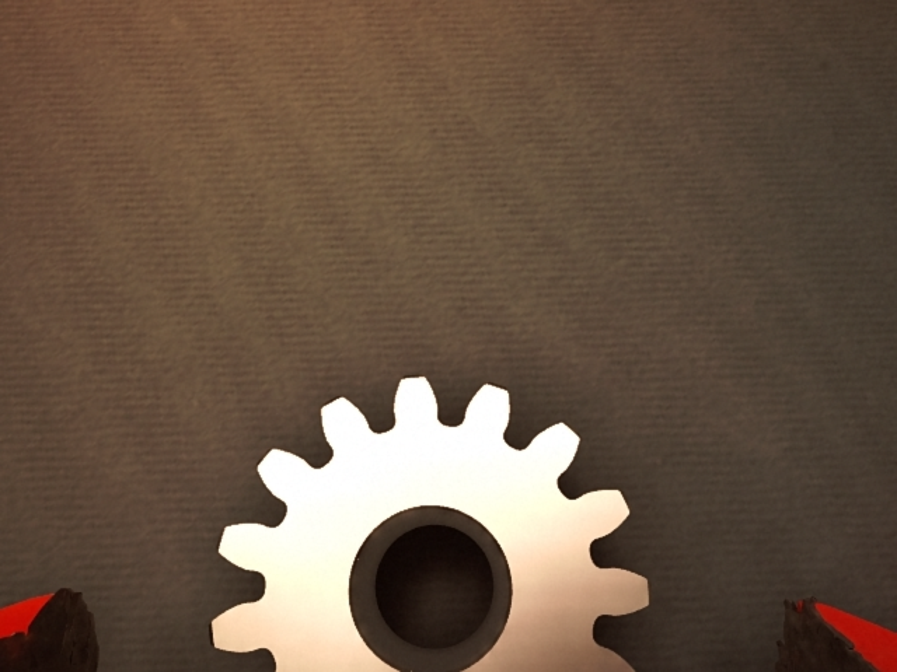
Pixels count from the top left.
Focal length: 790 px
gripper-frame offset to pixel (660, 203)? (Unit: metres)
You'd move 0.031 metres right, 0.035 metres up and 0.051 metres forward.
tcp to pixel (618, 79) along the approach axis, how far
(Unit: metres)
Pixel (618, 79): 0.063 metres.
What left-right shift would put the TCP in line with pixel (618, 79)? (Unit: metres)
It comes to 0.026 metres right.
